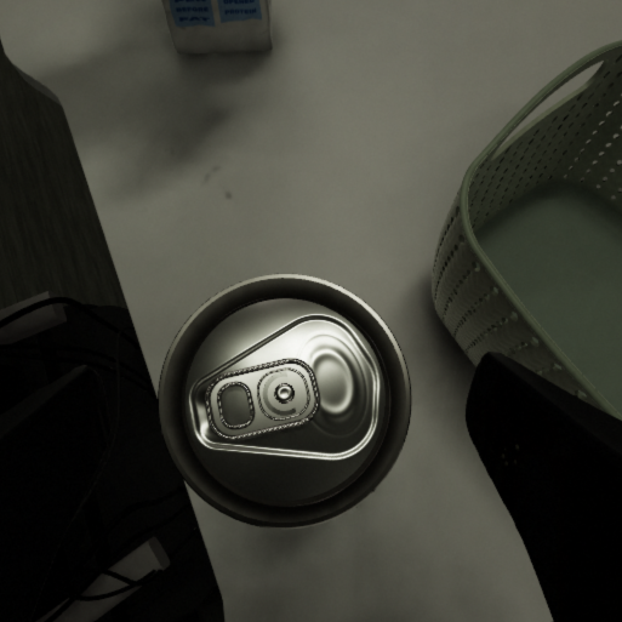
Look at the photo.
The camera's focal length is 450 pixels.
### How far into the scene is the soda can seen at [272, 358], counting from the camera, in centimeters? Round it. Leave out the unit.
10

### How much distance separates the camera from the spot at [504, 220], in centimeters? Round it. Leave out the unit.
27

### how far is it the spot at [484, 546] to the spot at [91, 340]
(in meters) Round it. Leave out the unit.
0.77

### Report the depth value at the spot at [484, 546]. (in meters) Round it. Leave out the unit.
0.22

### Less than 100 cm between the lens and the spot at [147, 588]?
Yep.

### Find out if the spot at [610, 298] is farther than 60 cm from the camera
Nope.

